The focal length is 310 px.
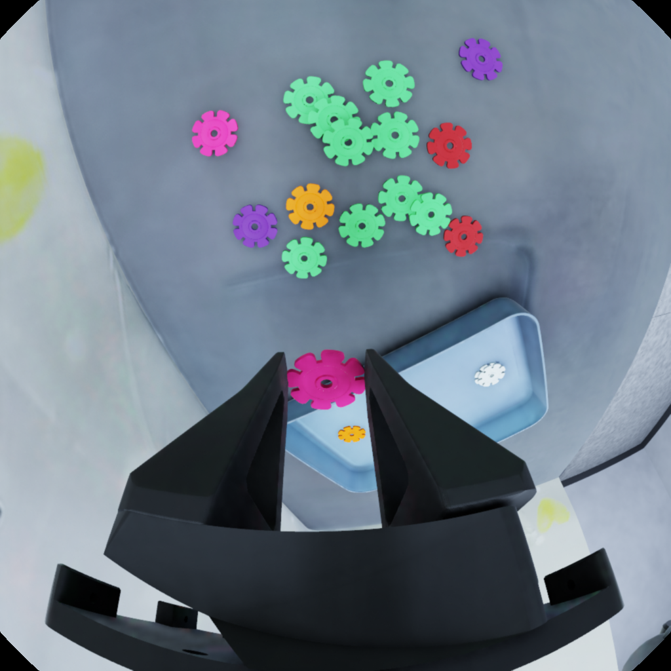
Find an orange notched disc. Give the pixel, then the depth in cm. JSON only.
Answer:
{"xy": [303, 196], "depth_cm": 18.9}

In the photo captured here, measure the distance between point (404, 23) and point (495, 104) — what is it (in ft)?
0.266

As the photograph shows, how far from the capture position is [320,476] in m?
0.413

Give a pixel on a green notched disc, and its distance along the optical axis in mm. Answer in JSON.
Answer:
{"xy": [301, 95], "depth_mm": 148}

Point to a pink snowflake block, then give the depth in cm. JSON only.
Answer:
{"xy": [343, 395], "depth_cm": 12.6}

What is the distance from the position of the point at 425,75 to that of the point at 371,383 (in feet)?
0.623

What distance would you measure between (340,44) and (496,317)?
0.221 m

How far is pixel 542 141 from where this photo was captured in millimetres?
160

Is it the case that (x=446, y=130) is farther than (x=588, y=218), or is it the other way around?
(x=588, y=218)

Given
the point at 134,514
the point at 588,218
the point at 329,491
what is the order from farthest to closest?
the point at 329,491 → the point at 588,218 → the point at 134,514

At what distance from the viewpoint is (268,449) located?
0.097 meters

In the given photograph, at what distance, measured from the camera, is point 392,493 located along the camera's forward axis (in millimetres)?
89

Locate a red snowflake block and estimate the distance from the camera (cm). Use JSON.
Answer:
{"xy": [459, 144], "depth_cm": 16.7}

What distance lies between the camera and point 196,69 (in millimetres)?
131

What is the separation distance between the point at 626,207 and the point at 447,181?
0.198 meters

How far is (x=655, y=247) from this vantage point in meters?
0.200

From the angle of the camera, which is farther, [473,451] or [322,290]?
[322,290]

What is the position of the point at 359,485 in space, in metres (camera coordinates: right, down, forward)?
(0.032, 0.198, 0.375)

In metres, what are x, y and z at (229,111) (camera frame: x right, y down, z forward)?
(-0.067, -0.143, 0.152)

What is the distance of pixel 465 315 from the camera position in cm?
24.2

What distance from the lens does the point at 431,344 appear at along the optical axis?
0.787 feet
